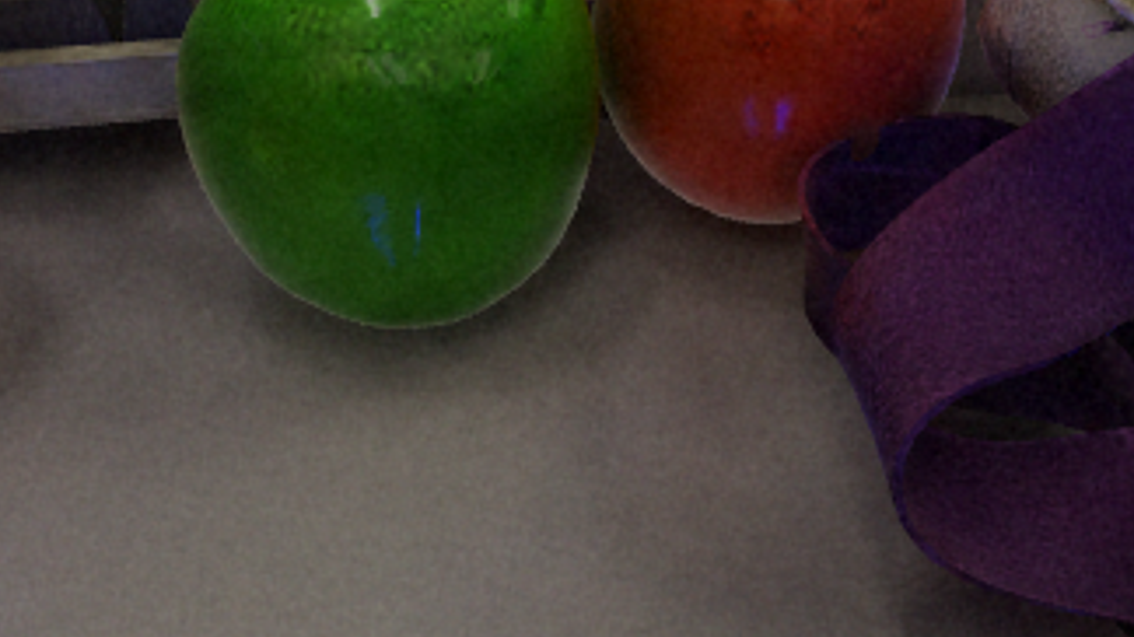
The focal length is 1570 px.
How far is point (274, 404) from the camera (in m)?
0.298
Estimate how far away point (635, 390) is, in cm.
29.9
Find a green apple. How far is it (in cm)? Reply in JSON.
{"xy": [467, 124], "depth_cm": 27.4}
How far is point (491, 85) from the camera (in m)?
0.274
